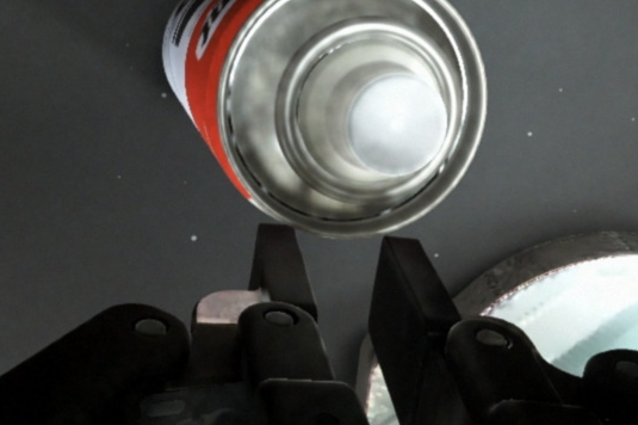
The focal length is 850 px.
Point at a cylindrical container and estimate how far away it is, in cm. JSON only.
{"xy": [367, 136], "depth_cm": 13.0}
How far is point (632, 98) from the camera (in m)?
0.301
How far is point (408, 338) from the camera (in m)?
0.142
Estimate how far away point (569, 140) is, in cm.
30.5
